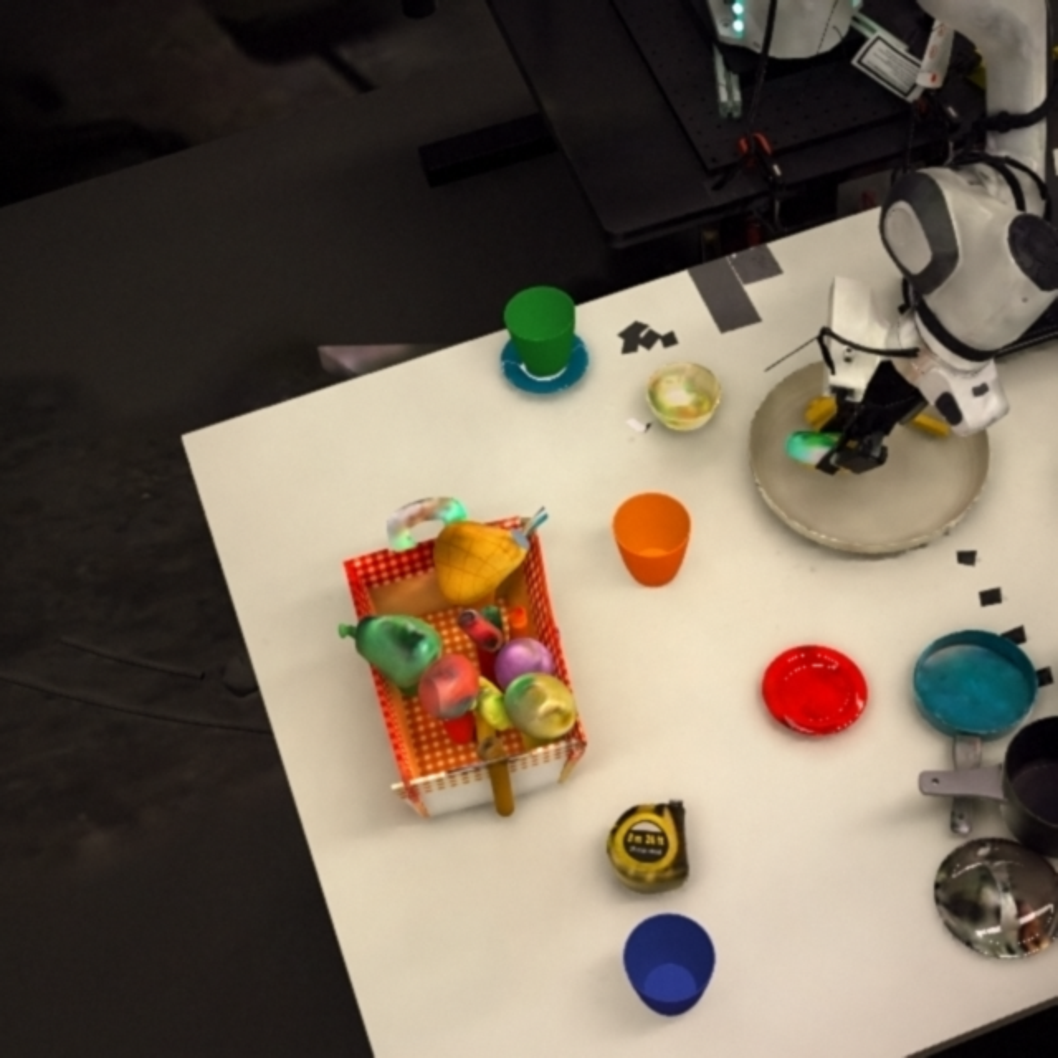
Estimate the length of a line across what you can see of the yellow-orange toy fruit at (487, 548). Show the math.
Real size ≈ 7.4 cm
Edge pixels: (451, 523), (515, 568)
Apparent size = √((515 - 451)² + (568 - 523)²) = 78 px
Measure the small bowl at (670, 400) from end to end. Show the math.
Real size ≈ 7.9 cm
Edge pixels: (646, 395), (720, 395)
Apparent size = 720 - 646 = 74 px
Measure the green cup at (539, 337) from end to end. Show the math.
Real size ≈ 9.7 cm
Edge pixels: (539, 287), (539, 376)
Apparent size = 376 - 287 = 89 px
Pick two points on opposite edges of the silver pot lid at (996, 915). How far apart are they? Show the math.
Real size ≈ 11.2 cm
Edge pixels: (996, 838), (996, 957)
Apparent size = 957 - 838 = 119 px
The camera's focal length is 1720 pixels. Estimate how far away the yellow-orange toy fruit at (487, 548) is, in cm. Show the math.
Depth = focal length · real size / apparent size = 1720 · 7.4 / 78 = 163.2 cm
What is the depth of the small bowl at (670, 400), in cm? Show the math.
Depth = focal length · real size / apparent size = 1720 · 7.9 / 74 = 183.6 cm
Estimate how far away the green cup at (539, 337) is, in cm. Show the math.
Depth = focal length · real size / apparent size = 1720 · 9.7 / 89 = 187.5 cm
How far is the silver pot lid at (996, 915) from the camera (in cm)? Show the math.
Depth = focal length · real size / apparent size = 1720 · 11.2 / 119 = 161.9 cm
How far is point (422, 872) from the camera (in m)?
1.595
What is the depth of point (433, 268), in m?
3.076
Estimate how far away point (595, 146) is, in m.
2.069
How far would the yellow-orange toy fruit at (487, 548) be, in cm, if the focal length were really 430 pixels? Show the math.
Depth = focal length · real size / apparent size = 430 · 7.4 / 78 = 40.8 cm
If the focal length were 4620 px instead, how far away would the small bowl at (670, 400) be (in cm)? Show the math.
Depth = focal length · real size / apparent size = 4620 · 7.9 / 74 = 493.2 cm
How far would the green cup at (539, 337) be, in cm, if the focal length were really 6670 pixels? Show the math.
Depth = focal length · real size / apparent size = 6670 · 9.7 / 89 = 727.0 cm
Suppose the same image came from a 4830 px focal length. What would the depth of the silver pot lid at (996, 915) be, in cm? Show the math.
Depth = focal length · real size / apparent size = 4830 · 11.2 / 119 = 454.6 cm
